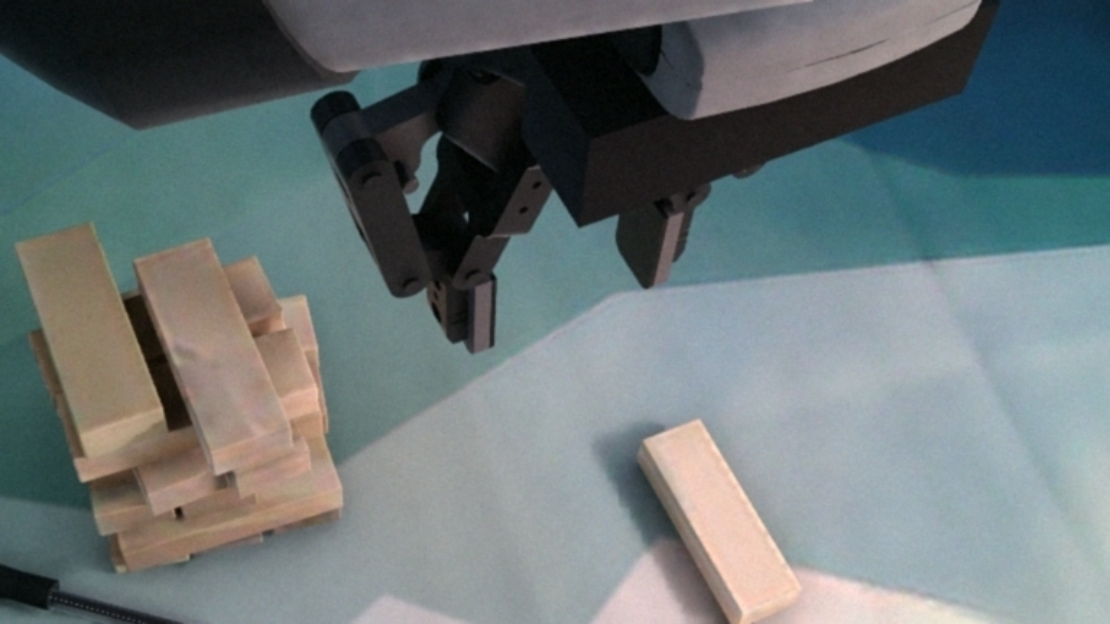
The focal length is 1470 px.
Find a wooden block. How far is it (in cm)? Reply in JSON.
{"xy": [736, 575], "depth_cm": 51.3}
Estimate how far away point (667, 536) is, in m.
0.54
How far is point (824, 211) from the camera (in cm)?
63.2
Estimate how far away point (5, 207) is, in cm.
59.3
